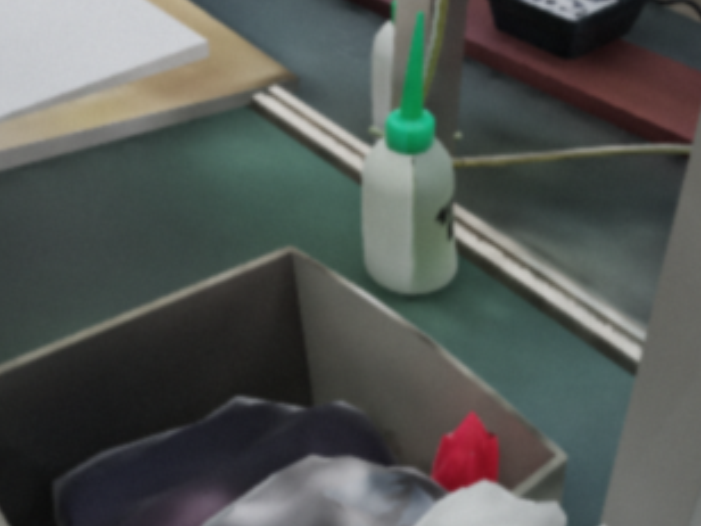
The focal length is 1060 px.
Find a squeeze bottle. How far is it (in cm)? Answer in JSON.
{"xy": [419, 253], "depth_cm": 65.5}
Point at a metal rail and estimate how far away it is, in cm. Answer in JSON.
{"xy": [542, 278], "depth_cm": 69.2}
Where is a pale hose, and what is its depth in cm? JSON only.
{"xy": [615, 151], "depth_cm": 78.7}
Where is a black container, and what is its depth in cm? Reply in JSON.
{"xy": [590, 10], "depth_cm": 92.5}
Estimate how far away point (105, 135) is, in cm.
79.0
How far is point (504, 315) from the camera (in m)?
0.668
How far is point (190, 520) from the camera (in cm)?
40.9
